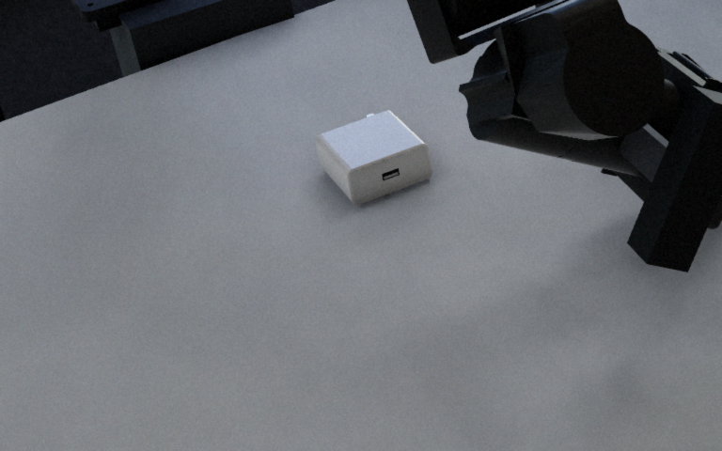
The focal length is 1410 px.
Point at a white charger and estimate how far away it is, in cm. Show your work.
Location: (395, 154)
Edges: (327, 173), (420, 138)
Span in pixels = √((420 − 327)² + (173 − 138)²) = 99 px
Actual span ≈ 6.9 cm
Depth = focal length × actual span / span in pixels = 1410 × 6.9 / 99 = 98.3 cm
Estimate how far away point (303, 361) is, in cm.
80.8
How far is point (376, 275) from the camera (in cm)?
86.8
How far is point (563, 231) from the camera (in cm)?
87.3
